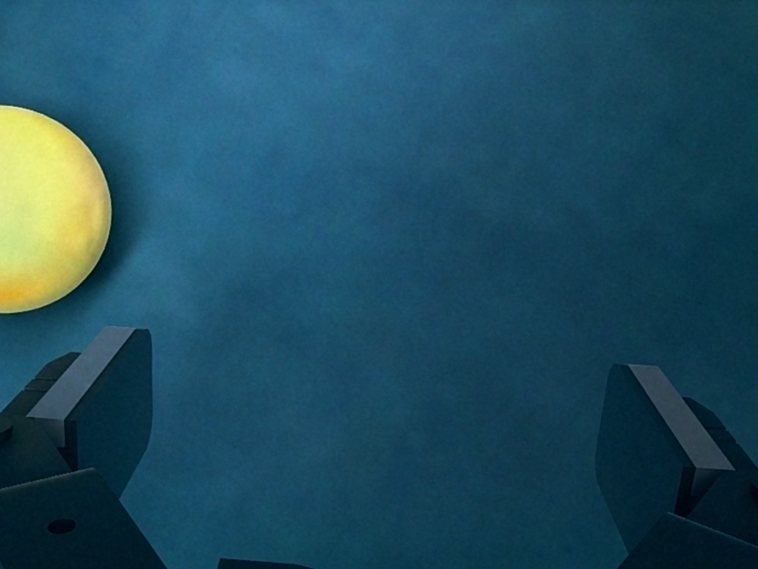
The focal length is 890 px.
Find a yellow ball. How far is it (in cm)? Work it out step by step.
Location: (34, 196)
Edge pixels: (3, 106), (3, 312)
Apparent size = 312 - 106 = 206 px
Actual size ~ 4.9 cm
Depth = focal length * actual size / apparent size = 890 * 4.9 / 206 = 21.2 cm
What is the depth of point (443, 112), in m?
0.25
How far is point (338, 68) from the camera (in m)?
0.25
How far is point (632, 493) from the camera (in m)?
0.13
